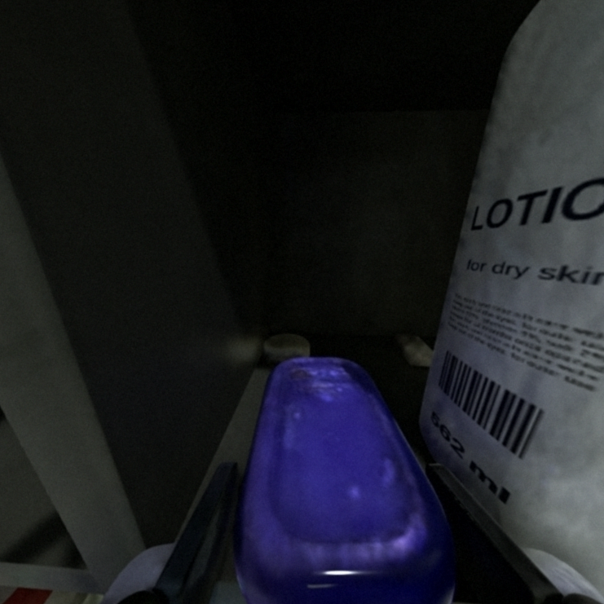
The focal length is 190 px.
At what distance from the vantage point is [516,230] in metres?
0.061

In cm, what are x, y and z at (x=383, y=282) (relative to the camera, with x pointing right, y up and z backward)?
(9.9, 2.3, -22.7)

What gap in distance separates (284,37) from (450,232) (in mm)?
215

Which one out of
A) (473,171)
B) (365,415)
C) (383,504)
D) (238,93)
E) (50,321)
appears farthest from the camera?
(473,171)

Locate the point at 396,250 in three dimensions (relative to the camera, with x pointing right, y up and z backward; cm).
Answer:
(10.9, 5.9, -21.6)

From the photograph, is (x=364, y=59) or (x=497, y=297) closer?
(x=497, y=297)

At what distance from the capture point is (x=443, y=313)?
3.77 inches

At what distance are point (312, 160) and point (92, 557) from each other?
0.279 m

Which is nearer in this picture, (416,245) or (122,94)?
(122,94)

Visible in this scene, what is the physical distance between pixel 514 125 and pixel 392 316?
0.197 meters

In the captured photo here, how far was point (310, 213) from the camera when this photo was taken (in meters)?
0.210

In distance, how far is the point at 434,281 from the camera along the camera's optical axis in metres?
0.224

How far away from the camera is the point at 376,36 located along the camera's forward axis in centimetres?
11.9

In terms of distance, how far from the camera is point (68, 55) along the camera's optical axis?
3.8cm

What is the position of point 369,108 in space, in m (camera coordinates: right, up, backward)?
(0.064, 0.181, -0.180)

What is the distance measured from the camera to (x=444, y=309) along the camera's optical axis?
0.313 ft

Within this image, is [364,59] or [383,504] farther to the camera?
[364,59]

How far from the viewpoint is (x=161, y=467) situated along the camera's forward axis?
6.4cm

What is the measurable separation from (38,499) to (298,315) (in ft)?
0.685

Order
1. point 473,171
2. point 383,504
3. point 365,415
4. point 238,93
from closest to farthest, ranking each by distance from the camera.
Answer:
1. point 383,504
2. point 365,415
3. point 238,93
4. point 473,171

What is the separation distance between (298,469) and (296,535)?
0.055 feet

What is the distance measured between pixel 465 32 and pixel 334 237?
0.148 metres

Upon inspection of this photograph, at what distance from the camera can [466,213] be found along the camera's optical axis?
84 millimetres
